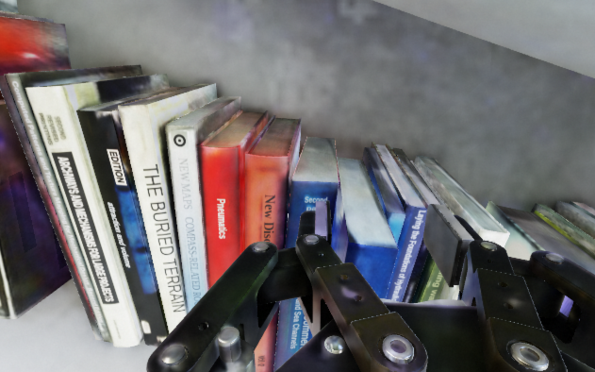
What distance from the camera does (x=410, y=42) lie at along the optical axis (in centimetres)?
33.5

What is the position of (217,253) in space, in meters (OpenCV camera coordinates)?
(-0.066, 0.055, 0.260)

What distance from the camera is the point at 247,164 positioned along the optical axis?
227mm

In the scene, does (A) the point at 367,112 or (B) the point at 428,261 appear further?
(A) the point at 367,112

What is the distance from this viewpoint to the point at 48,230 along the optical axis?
31.0 centimetres

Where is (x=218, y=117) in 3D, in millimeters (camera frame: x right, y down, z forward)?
(-70, -60, 282)

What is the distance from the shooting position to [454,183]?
0.924 ft

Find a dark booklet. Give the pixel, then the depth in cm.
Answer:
(107, 73), 29.7 cm

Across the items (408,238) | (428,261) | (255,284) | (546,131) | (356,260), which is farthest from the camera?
(546,131)

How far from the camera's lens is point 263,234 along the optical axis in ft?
0.809

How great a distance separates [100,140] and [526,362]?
0.849 feet

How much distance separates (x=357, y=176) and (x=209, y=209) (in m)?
0.119

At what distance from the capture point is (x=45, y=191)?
0.797 feet

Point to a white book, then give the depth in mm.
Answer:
[490, 231], 202 mm

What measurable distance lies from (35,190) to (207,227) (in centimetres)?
17.3

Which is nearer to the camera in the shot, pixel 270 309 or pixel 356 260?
pixel 270 309

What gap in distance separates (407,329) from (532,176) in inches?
15.39

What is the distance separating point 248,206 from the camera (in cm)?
24.0

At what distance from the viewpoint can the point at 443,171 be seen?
12.30 inches
